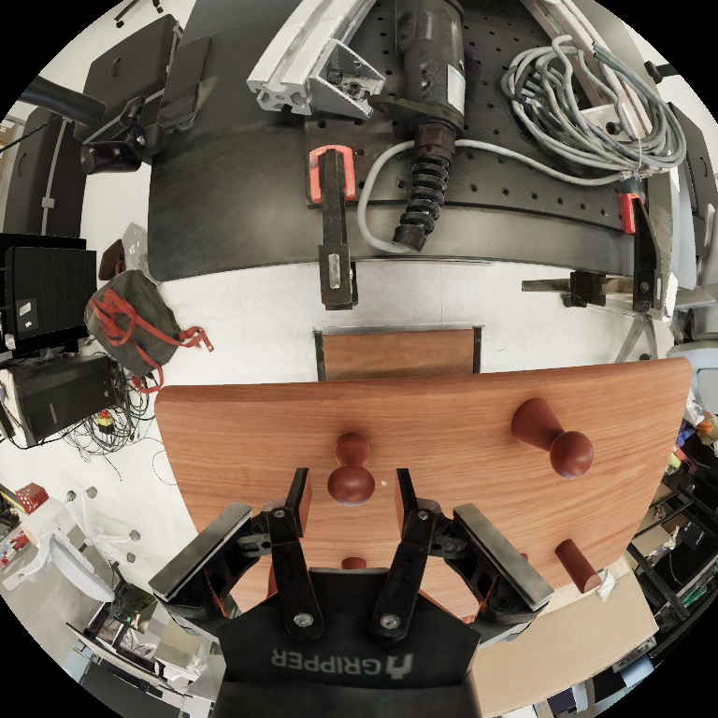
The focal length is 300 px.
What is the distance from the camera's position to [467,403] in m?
0.201

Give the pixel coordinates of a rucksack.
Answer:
(136, 302)

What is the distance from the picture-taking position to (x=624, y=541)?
26.0 cm

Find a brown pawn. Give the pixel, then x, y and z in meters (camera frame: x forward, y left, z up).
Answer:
[544, 431], at (0.172, -0.128, -0.050)

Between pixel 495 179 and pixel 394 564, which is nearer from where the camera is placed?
pixel 394 564

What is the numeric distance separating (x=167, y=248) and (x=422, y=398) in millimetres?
226

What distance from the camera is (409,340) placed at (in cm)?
89.7

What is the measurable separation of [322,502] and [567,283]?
13.72 inches

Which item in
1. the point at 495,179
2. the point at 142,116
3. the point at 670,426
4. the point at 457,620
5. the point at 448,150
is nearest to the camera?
the point at 457,620

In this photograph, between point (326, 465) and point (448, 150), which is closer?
point (448, 150)

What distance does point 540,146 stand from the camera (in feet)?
0.515

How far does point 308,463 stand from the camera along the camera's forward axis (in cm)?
21.1

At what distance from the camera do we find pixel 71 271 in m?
0.719

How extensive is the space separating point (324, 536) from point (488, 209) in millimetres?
298

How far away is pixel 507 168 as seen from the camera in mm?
164

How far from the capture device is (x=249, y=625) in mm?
62

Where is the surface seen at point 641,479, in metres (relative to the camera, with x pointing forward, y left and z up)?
(0.230, -0.359, -0.152)

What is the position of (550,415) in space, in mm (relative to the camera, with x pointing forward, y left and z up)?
(179, -137, -41)

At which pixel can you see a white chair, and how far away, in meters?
(134, 535), 1.152 meters

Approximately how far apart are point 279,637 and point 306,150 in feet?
0.814
